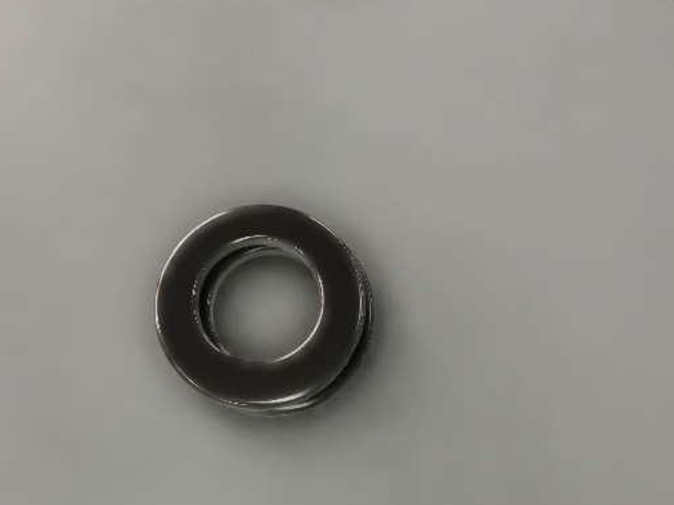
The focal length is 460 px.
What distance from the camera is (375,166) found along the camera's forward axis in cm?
9.5

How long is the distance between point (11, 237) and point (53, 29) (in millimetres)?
56

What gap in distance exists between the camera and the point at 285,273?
8.5 cm

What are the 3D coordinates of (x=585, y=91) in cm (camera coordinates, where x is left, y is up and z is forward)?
(-5.0, 3.4, 10.6)

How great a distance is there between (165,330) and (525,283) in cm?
6.3

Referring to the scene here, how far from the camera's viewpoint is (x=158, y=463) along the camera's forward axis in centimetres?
7.1

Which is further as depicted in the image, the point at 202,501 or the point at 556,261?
the point at 556,261

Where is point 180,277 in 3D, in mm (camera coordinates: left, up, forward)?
(28, -4, 76)

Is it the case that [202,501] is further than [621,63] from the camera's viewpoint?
No

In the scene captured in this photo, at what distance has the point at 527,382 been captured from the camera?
8.2 cm

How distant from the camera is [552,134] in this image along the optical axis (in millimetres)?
101

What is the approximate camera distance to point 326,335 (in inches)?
2.93

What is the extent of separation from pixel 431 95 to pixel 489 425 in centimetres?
6.6

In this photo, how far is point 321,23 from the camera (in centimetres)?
10.9

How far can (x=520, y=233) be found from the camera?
0.092 metres

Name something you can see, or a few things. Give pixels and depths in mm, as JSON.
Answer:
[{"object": "large silver washer", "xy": [269, 388], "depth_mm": 70}]
